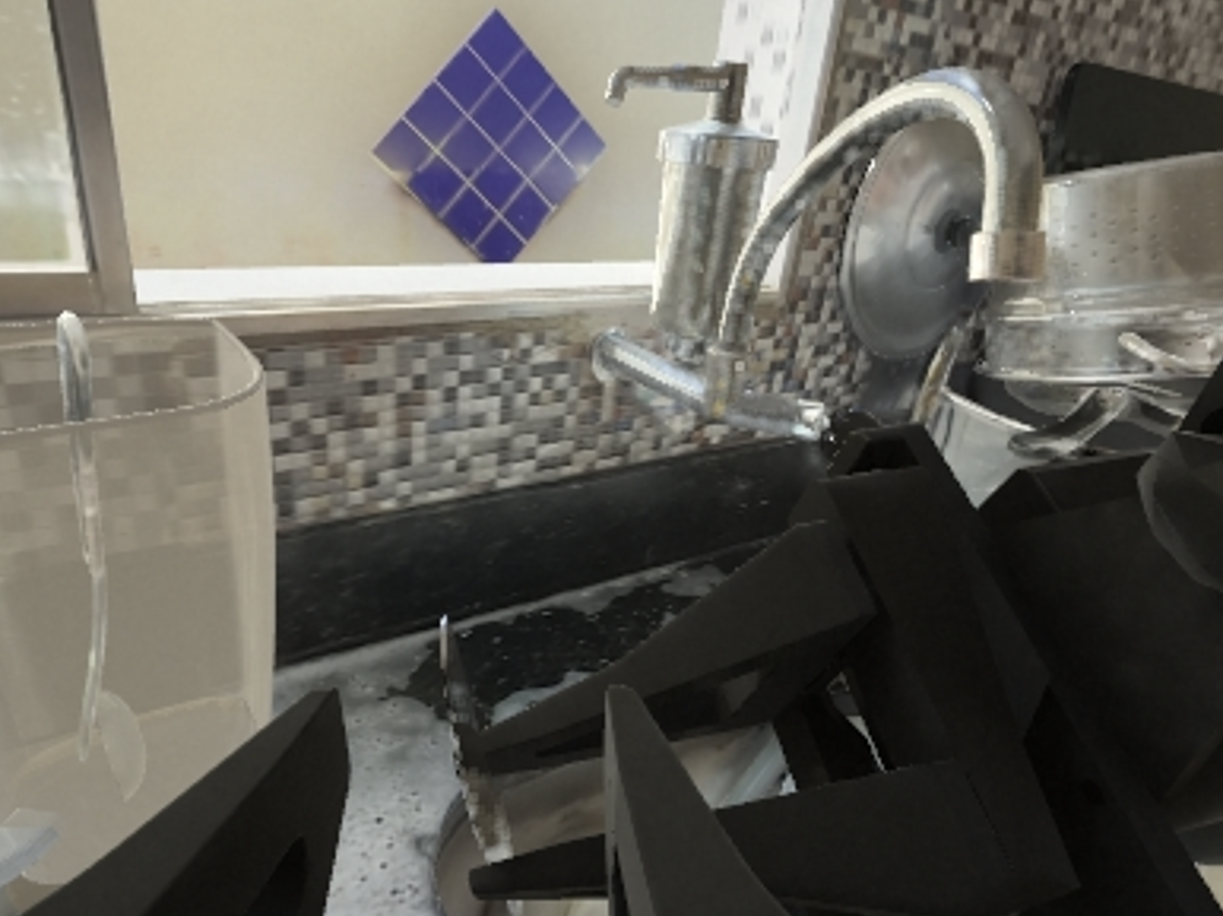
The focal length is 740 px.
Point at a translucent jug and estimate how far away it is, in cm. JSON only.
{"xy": [20, 597], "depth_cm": 27.0}
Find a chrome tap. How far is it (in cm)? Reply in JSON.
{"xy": [708, 258], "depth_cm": 47.0}
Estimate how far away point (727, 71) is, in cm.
44.6
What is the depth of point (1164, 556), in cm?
10.4
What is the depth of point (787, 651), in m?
0.127
